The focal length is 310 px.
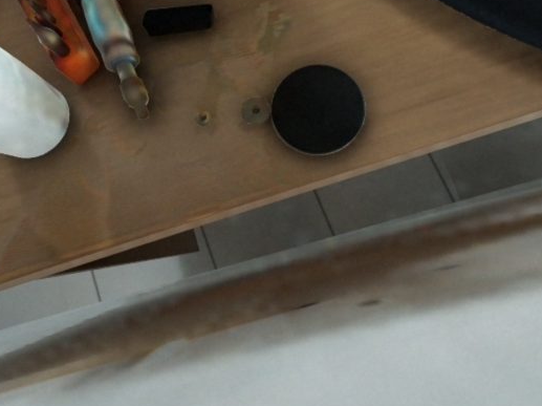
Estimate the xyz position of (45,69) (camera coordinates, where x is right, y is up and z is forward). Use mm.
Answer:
(-109, 65, 140)

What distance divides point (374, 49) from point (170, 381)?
0.510 ft

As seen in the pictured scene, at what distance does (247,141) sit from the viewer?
13.4cm

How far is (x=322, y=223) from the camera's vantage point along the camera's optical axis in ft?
3.007

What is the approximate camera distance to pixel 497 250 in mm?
171

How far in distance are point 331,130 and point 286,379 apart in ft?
0.293

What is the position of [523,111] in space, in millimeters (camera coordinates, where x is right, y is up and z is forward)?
(105, 39, 133)

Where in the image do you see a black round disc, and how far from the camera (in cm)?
(305,97), 12.8 cm

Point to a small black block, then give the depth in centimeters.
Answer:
(190, 14), 13.2 centimeters

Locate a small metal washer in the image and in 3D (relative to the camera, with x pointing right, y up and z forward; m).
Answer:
[248, 118], at (-0.010, 0.038, 0.132)

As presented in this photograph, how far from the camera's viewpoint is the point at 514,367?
0.066m

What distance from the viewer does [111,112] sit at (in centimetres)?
13.7

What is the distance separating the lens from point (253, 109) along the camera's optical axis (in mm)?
136

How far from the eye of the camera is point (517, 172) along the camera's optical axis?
0.922 meters

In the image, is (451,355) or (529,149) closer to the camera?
(451,355)

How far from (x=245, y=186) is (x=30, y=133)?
8.8 centimetres

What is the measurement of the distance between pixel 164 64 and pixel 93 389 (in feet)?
0.457

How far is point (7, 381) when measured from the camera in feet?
0.583

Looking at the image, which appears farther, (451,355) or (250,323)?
(250,323)

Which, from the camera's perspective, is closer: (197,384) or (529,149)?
(197,384)
